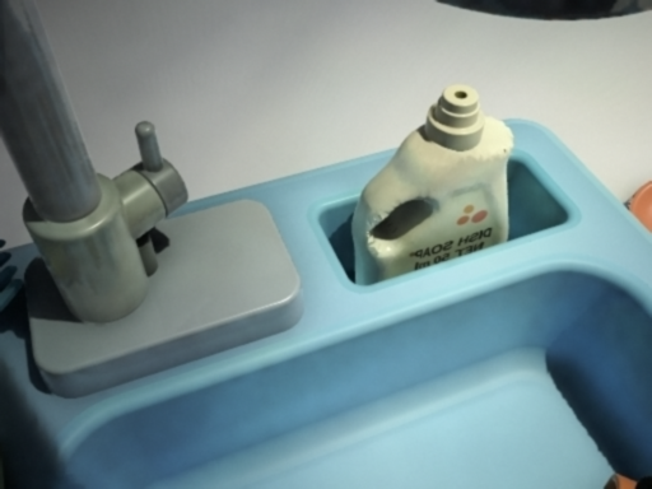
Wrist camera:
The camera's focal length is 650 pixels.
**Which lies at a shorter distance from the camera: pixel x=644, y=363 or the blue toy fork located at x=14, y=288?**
blue toy fork located at x=14, y=288

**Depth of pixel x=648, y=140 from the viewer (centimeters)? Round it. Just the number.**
43

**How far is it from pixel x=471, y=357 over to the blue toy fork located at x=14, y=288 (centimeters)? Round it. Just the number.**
17

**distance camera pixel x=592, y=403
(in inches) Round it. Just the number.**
10

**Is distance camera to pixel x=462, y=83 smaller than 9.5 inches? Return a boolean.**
false

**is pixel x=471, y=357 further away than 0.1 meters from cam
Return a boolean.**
true

